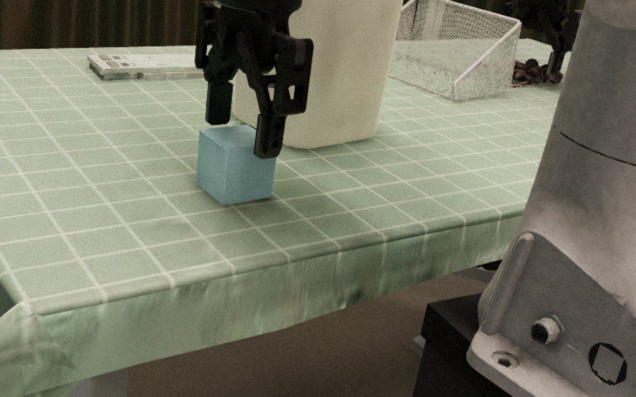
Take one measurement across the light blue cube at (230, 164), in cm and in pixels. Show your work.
Actual span ~ 7.1 cm
Endpoints: (197, 162), (274, 167)
Apparent span = sqrt((274 - 197)**2 + (167 - 162)**2) = 77 px
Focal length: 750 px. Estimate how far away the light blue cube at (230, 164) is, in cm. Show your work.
Distance = focal length * actual span / apparent span = 750 * 7.1 / 77 = 69.2 cm
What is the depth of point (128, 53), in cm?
104.7
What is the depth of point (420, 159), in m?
0.82
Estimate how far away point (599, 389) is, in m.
0.41
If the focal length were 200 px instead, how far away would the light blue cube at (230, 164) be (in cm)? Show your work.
Distance = focal length * actual span / apparent span = 200 * 7.1 / 77 = 18.4 cm
